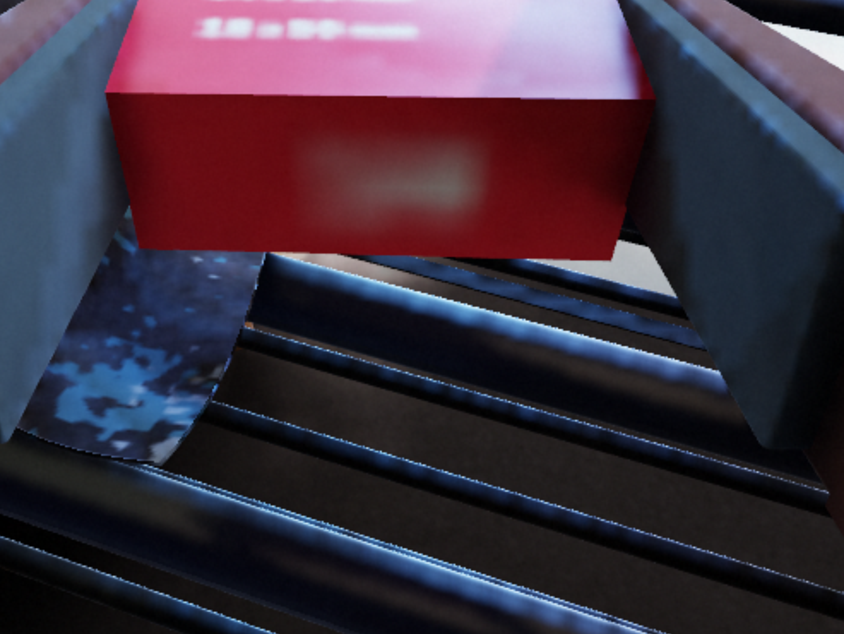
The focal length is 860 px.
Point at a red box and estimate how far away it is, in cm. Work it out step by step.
Position in the image: (266, 43)
Edges: (123, 38), (638, 52)
Span in the image = √((638 − 123)² + (52 − 38)²) = 515 px
Physical span ≈ 5.2 cm
Distance = focal length × physical span ÷ span in the image = 860 × 5.2 ÷ 515 = 8.7 cm
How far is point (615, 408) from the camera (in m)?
0.143
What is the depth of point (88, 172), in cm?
7.6
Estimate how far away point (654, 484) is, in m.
0.657
